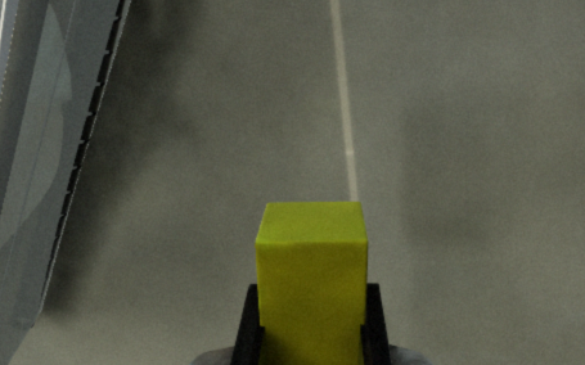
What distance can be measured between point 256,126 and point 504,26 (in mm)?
110

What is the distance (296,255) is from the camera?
0.128m

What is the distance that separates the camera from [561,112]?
204 mm

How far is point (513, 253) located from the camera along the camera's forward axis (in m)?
0.229

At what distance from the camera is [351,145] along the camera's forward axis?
0.217 metres

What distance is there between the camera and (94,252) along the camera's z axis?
248 mm

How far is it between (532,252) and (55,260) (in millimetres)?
233

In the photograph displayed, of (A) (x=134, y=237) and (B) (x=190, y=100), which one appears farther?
(A) (x=134, y=237)

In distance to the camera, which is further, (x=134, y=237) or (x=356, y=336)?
(x=134, y=237)

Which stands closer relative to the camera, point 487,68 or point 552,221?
point 487,68

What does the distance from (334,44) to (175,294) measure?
0.146 metres

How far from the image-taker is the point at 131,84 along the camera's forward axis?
8.54 inches

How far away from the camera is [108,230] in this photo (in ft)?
0.797

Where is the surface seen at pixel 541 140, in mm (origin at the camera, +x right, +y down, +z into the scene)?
(109, -18, 209)

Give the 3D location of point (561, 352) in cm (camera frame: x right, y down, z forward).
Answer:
(14.1, 8.9, 24.6)

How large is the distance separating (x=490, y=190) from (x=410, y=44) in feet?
0.248

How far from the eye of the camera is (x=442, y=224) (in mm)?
227
